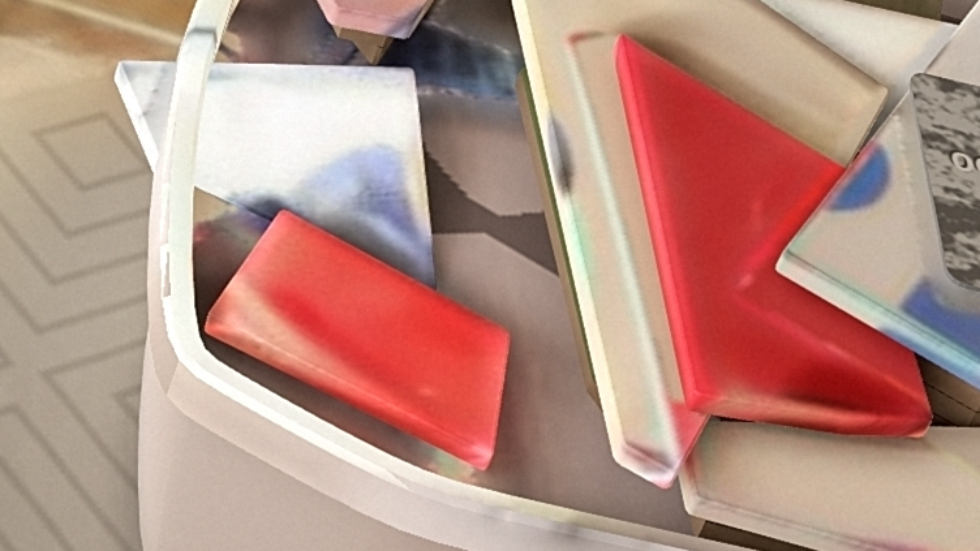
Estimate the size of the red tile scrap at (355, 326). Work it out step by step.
Physical span ≈ 4.3 cm
Endpoints: (239, 268), (500, 398)
Span in the image = √((500 − 239)² + (398 − 268)²) = 292 px
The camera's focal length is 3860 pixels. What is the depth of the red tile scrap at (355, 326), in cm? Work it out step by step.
Distance = focal length × physical span ÷ span in the image = 3860 × 4.3 ÷ 292 = 56.8 cm
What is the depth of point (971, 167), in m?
0.61
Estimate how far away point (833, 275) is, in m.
0.58
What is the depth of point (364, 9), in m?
0.61
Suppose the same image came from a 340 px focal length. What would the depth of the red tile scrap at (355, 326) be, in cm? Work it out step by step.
Distance = focal length × physical span ÷ span in the image = 340 × 4.3 ÷ 292 = 5.0 cm
